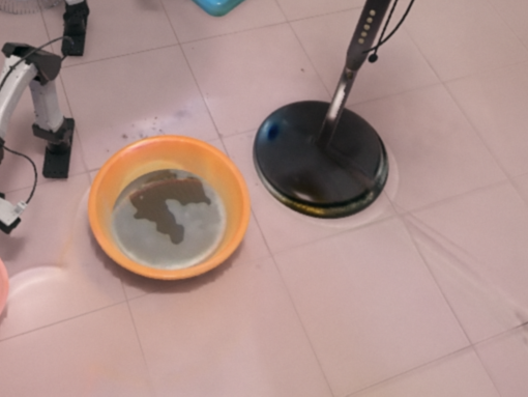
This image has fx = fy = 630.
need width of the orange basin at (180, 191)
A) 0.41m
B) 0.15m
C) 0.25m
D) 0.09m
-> A)
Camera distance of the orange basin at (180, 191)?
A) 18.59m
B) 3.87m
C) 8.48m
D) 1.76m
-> D)
